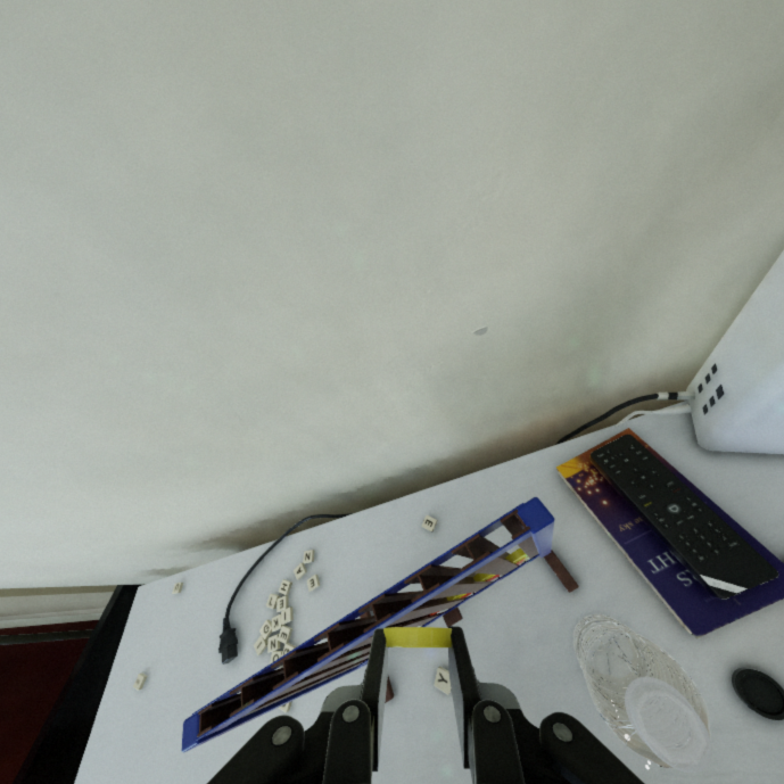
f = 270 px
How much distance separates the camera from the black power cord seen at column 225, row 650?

44.3cm.

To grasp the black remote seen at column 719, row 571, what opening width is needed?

5.6cm.

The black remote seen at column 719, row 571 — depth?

24.6cm.

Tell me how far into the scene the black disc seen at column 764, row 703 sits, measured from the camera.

23.4cm.

